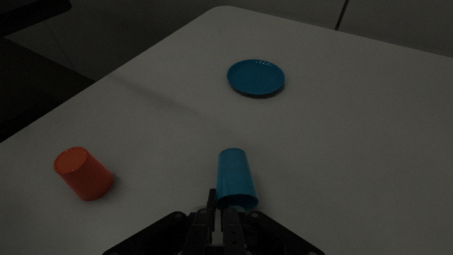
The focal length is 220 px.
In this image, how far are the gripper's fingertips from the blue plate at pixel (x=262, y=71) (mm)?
258 mm
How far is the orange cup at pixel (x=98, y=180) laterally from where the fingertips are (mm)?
128 mm left
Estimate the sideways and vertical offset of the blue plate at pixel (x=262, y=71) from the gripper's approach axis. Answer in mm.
73 mm right / 133 mm up
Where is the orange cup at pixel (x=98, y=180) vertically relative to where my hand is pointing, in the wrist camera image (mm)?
10 mm up
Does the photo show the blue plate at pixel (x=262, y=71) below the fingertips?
no
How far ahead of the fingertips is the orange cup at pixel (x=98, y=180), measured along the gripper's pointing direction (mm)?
21 mm
